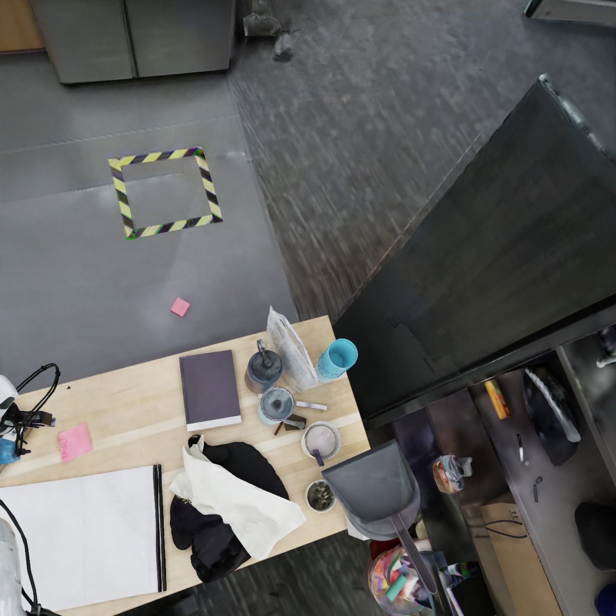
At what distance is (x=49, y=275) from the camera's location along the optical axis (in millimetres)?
2502

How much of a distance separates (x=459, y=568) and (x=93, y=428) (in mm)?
1324

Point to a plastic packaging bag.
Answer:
(292, 368)

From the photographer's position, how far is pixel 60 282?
2500mm

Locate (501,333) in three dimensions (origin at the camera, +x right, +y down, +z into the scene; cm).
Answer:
(47.9, 6.4, 128.4)

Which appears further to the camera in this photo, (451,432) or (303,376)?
(451,432)

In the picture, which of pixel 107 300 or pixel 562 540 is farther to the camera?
pixel 107 300

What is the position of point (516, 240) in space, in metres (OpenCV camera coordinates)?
(0.437, -0.142, 1.092)

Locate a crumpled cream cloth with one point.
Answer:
(201,485)

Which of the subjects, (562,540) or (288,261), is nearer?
(562,540)

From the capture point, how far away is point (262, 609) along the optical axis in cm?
222.5

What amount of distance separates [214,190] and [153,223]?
37.9 cm

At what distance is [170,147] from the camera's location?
2.844m

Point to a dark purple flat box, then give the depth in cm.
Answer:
(218, 376), 147.3 cm

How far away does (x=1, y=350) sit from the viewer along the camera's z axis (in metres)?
2.354

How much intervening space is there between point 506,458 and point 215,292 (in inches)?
64.77

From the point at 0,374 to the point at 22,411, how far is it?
135.9 centimetres

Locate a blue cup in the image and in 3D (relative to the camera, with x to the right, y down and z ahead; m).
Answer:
(344,352), at (0.099, 0.120, 1.399)

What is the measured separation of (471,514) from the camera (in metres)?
1.724

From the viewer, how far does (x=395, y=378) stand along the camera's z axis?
6.416 feet

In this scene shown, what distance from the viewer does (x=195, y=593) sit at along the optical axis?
7.208 ft

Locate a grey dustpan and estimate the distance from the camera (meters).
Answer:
(384, 472), 1.337 meters
